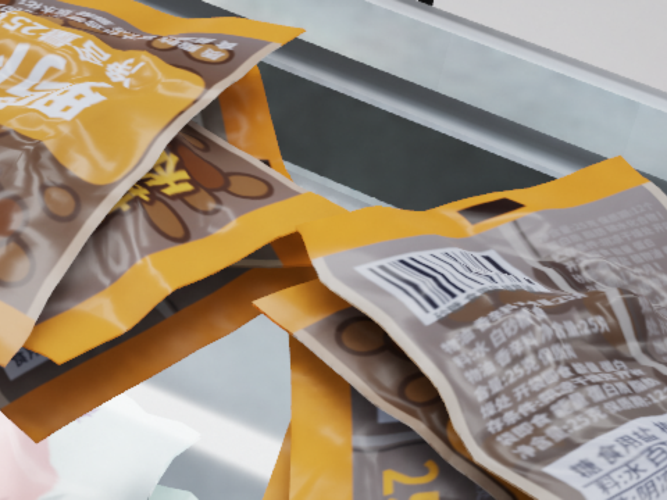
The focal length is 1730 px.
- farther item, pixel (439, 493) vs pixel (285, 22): pixel (285, 22)
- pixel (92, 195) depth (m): 0.307
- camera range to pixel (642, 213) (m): 0.322
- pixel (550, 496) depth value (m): 0.259
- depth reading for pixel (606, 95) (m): 0.419
